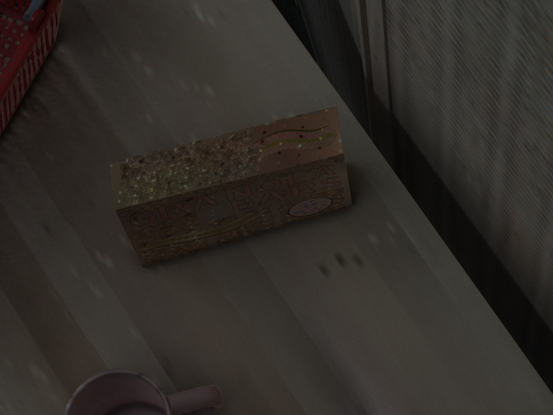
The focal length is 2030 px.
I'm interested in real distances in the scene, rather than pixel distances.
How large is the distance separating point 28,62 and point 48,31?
3.0 cm

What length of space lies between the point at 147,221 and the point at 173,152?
5.7cm

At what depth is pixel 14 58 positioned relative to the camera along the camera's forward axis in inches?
55.85

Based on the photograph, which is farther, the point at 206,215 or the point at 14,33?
the point at 14,33

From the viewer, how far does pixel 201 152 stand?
1406mm

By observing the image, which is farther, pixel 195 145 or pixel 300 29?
pixel 300 29

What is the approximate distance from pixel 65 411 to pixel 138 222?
0.145 meters

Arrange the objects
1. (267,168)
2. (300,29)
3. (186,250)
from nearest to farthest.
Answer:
(267,168), (186,250), (300,29)

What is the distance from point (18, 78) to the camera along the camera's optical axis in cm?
156.2

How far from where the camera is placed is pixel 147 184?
4.600ft

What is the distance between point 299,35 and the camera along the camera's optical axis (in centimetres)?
239.8

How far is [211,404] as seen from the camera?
1.394m

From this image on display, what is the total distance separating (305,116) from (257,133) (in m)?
0.036

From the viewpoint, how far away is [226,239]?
4.934 ft

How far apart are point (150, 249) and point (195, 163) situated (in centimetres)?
10.5

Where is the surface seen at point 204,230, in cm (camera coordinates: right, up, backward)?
(-5.2, -1.6, -147.6)

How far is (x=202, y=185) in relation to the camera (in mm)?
1399

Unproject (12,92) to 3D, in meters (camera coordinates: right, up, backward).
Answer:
(-0.194, 0.085, -1.496)

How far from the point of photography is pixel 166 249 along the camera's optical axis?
149.0 cm

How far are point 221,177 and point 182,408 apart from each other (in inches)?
6.32

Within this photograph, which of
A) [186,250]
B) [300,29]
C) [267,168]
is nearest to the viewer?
[267,168]

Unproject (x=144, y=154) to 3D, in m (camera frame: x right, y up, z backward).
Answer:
(-0.091, 0.036, -1.410)
